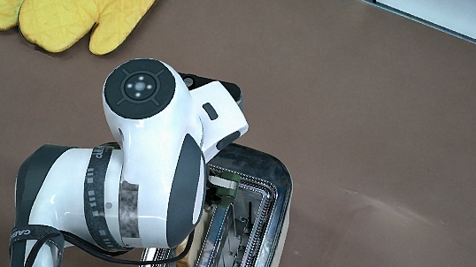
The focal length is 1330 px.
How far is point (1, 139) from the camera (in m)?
1.907
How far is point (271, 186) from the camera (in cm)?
167.9
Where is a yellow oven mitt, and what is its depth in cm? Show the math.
Position in the image: (65, 3)
Opposite edges: (20, 6), (150, 6)
Size in pixels = 150 − 20 = 130 px
Physical size ≈ 18.9 cm
Depth = focal length × physical size ÷ size in pixels = 1330 × 18.9 ÷ 130 = 193.4 cm
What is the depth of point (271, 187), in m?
1.679
